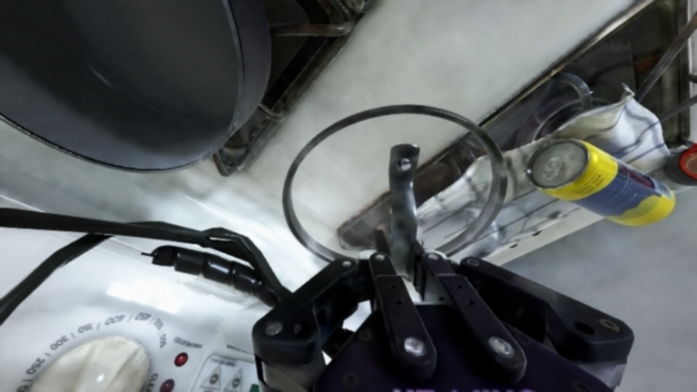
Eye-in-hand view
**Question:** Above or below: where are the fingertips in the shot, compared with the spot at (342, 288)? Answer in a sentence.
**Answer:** The fingertips appear above the spot at (342, 288) in the shot.

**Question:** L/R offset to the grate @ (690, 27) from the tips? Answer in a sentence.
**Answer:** I'd say 25.5 cm right.

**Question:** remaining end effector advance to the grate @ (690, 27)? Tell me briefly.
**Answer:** About 6.5 cm.

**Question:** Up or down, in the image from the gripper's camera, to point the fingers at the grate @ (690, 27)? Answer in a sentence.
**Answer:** Move the hand up.

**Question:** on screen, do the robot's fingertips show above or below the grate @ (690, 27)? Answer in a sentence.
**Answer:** In the shot, the robot's fingertips are below the grate @ (690, 27).

